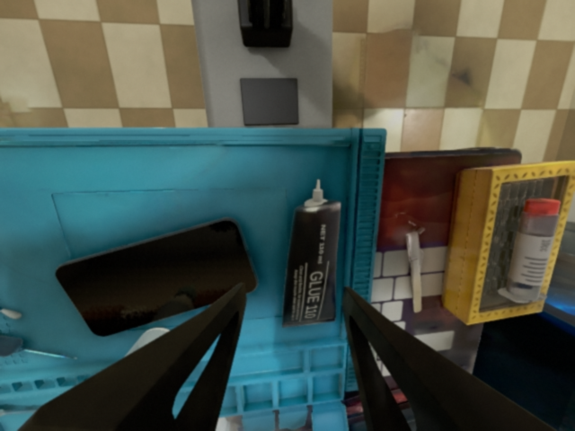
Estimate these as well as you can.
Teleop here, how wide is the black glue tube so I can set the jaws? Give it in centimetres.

4.1

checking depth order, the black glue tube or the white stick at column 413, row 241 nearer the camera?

black glue tube

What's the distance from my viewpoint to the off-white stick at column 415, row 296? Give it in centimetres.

20.8

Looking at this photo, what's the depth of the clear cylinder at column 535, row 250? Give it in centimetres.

15.2

